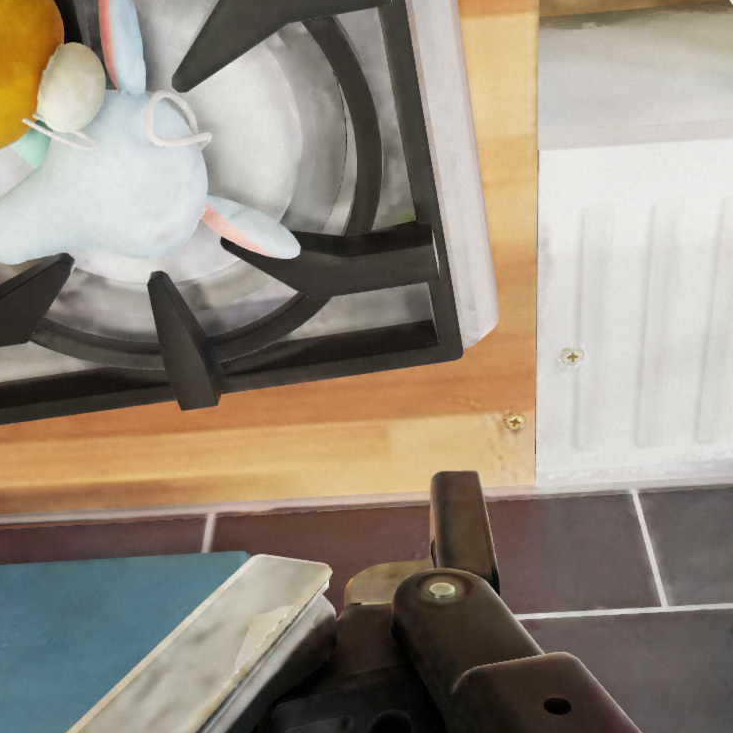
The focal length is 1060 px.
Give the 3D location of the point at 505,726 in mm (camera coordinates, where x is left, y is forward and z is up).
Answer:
(-12, 89, -30)

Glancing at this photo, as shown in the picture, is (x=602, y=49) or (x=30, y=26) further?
(x=602, y=49)

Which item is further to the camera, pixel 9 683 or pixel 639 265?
pixel 639 265

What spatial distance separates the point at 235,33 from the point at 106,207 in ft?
0.144

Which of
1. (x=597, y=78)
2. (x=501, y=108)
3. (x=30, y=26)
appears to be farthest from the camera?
(x=597, y=78)

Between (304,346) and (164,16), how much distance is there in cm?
9.1

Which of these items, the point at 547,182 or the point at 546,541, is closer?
the point at 547,182

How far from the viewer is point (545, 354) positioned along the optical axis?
1.000 ft

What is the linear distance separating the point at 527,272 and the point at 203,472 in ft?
0.398

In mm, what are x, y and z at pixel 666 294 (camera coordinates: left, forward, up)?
(-84, 293, 20)

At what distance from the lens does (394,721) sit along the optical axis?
0.382 feet

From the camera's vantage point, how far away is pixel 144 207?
218 millimetres

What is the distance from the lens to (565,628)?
0.291 meters

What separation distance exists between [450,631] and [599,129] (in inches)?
7.62

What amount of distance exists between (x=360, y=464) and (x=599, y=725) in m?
0.245

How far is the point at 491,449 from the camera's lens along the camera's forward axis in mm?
328

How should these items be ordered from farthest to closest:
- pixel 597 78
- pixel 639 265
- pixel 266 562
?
1. pixel 597 78
2. pixel 639 265
3. pixel 266 562

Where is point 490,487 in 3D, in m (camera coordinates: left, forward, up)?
(-0.040, 0.337, -0.039)

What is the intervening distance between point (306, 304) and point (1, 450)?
0.127m

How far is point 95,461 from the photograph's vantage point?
1.094 feet

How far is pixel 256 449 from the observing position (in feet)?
1.081

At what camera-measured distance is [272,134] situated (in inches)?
9.60

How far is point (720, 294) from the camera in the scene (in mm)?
293
